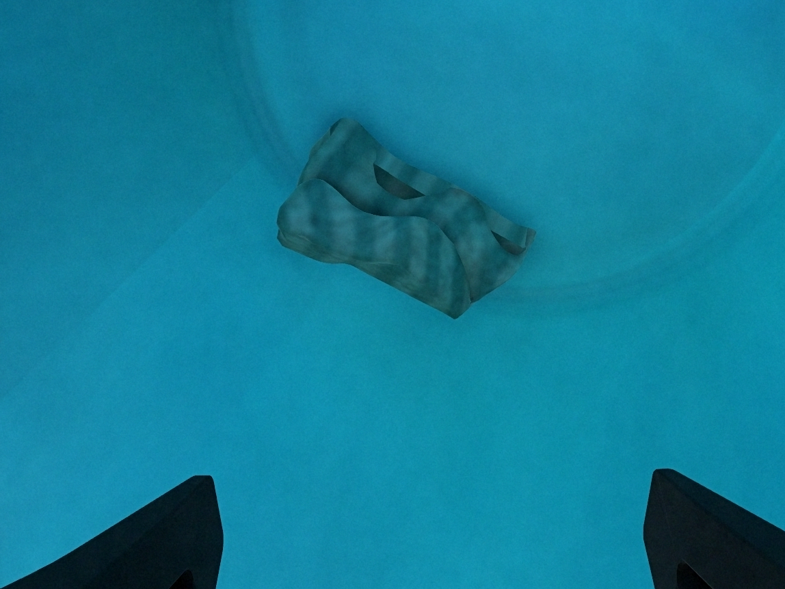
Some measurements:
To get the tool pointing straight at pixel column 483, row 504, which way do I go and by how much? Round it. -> right by 2 centimeters / down by 10 centimeters
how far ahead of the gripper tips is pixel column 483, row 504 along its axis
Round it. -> about 11 centimeters
